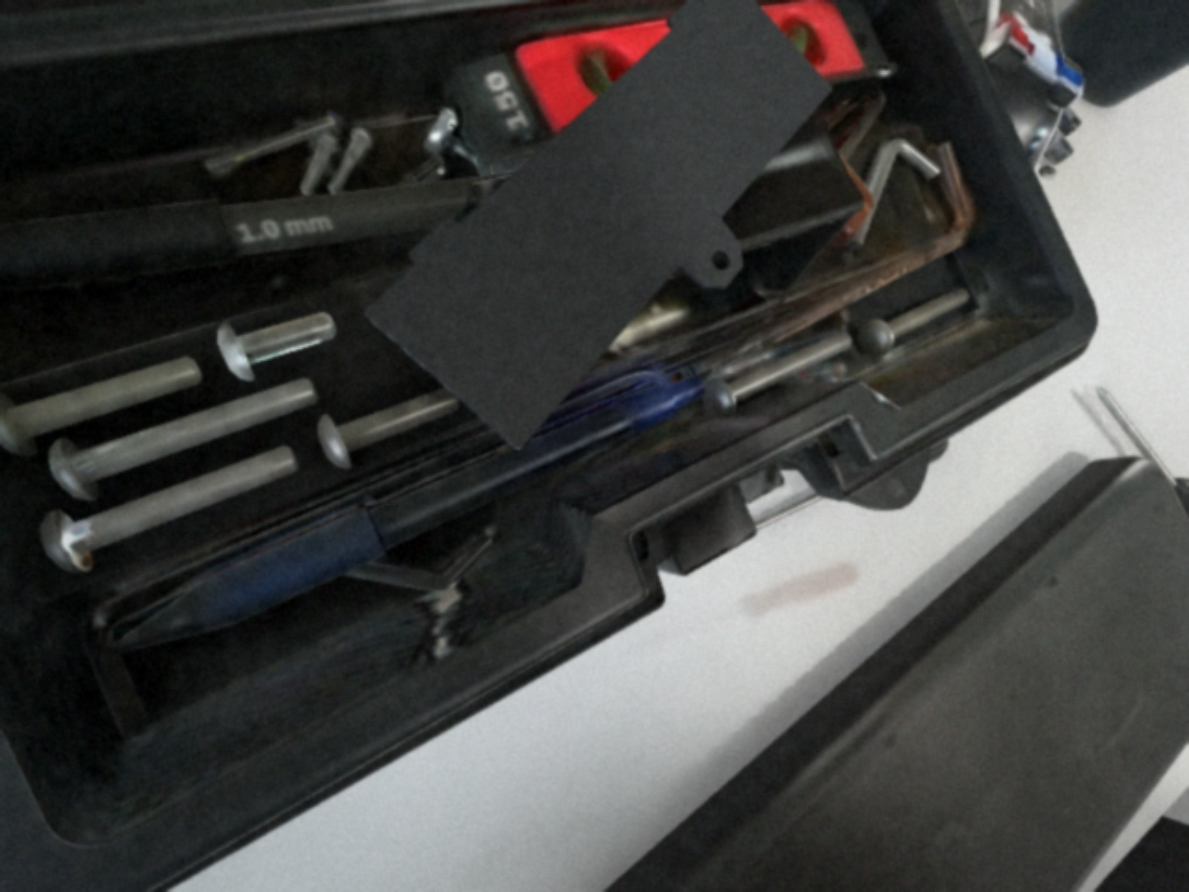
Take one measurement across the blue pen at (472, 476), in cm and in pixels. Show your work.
Actual size: about 12.7 cm
Opposite edges: (109, 649), (672, 381)
Size in the image = sqrt((672 - 109)^2 + (649 - 381)^2) = 624 px
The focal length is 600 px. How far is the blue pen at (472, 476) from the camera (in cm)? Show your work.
Depth = focal length * actual size / size in the image = 600 * 12.7 / 624 = 12.2 cm
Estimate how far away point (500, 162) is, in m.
0.145
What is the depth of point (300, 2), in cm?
12.4
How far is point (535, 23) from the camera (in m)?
0.150
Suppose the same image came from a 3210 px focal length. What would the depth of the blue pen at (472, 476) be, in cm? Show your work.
Depth = focal length * actual size / size in the image = 3210 * 12.7 / 624 = 65.3 cm
